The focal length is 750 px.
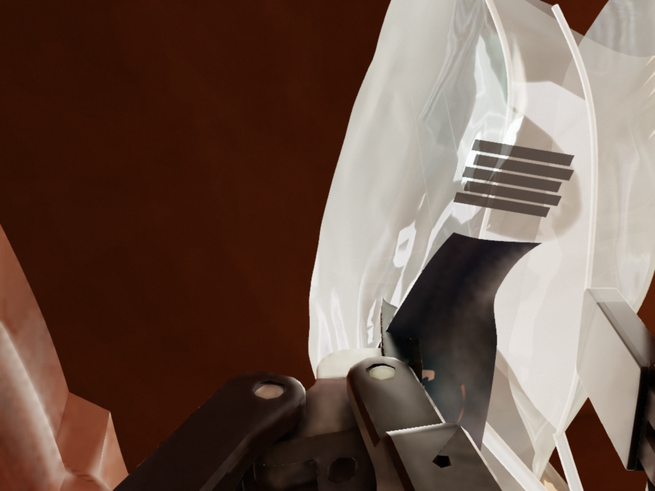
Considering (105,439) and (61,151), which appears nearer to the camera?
(105,439)

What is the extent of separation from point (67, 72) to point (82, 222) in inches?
2.04

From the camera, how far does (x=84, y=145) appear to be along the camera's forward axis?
22.2 cm

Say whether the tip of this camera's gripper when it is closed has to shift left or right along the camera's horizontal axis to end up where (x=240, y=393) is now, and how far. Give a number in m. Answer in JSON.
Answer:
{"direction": "left", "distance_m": 0.051}

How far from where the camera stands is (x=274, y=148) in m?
0.213

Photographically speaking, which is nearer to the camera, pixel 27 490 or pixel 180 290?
pixel 27 490

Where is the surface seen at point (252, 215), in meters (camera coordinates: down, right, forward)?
(-0.009, -0.023, 0.228)

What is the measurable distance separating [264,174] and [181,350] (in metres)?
0.083

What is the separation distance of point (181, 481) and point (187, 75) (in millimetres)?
131

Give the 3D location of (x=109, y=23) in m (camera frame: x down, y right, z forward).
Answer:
(-0.059, -0.058, 0.198)

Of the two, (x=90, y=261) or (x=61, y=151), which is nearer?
(x=61, y=151)

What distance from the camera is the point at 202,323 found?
0.847ft

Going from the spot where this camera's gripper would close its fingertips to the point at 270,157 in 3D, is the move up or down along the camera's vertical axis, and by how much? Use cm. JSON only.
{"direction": "up", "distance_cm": 4.3}

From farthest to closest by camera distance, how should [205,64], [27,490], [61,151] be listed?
1. [61,151]
2. [205,64]
3. [27,490]

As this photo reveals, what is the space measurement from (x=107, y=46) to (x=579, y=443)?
0.190 m

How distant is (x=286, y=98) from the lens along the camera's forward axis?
20.3 cm

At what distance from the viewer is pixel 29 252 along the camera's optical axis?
0.824 ft

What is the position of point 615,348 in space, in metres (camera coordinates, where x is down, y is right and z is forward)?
(0.020, 0.055, 0.143)

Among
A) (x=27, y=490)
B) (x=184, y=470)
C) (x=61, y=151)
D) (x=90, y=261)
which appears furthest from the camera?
(x=90, y=261)

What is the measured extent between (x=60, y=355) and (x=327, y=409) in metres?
0.185

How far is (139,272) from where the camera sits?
0.249 metres

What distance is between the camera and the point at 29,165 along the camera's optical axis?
0.755 feet

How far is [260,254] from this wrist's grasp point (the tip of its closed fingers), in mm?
90

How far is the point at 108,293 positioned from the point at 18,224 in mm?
37

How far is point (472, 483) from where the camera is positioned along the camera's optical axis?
0.298 feet

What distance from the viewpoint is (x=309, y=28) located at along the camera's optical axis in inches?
7.50

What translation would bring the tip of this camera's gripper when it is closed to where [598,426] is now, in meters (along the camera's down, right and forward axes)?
(0.042, 0.052, 0.078)
